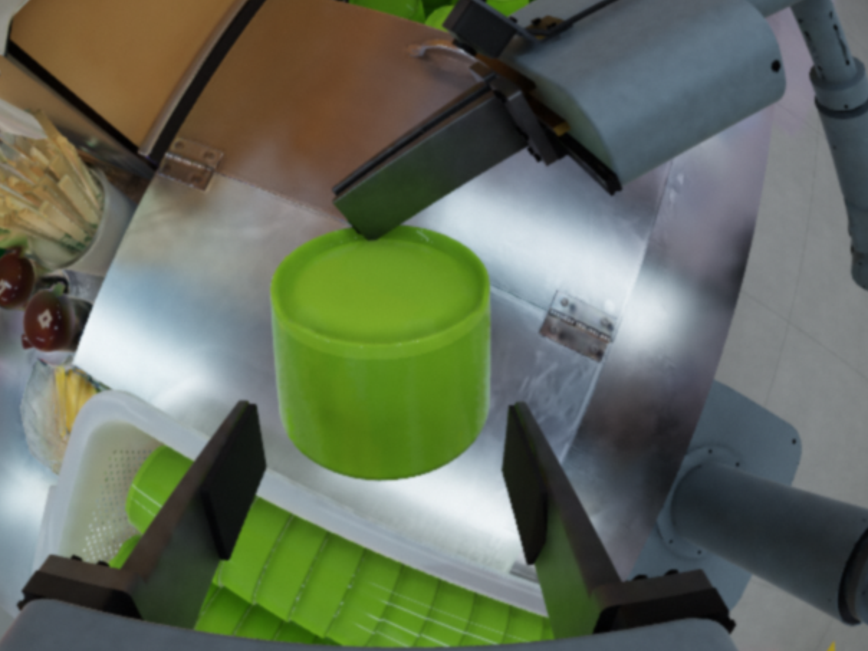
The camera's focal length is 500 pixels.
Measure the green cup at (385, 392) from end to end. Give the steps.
Physical size ~ 10.9 cm
Opposite edges: (377, 240), (390, 479)
Size in the image = sqrt((390 - 377)**2 + (479 - 240)**2) = 239 px
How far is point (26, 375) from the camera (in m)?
0.51
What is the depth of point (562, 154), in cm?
19.3
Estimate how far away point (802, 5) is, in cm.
18.4
